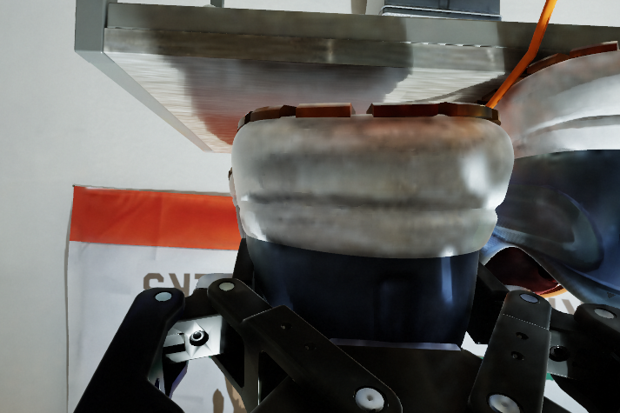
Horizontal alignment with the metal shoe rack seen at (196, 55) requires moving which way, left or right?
Left.
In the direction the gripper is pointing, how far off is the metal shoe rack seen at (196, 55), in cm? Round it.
5 centimetres.
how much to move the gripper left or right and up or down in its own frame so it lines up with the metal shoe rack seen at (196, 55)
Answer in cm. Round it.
7 centimetres to the left, 8 centimetres up.
